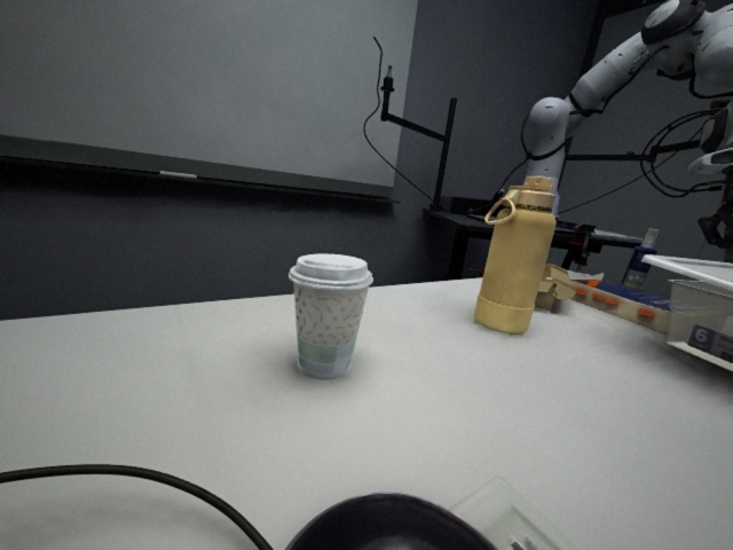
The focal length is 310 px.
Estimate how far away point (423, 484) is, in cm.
23.9
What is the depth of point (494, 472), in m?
0.26
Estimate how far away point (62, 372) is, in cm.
31.2
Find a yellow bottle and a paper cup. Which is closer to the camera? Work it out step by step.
Yellow bottle: pixel (519, 288), depth ≈ 51.3 cm
Paper cup: pixel (321, 313), depth ≈ 31.9 cm
Compare the depths: 31.9 < 51.3
Closer to the camera: paper cup
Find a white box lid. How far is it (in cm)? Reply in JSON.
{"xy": [690, 268], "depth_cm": 45.3}
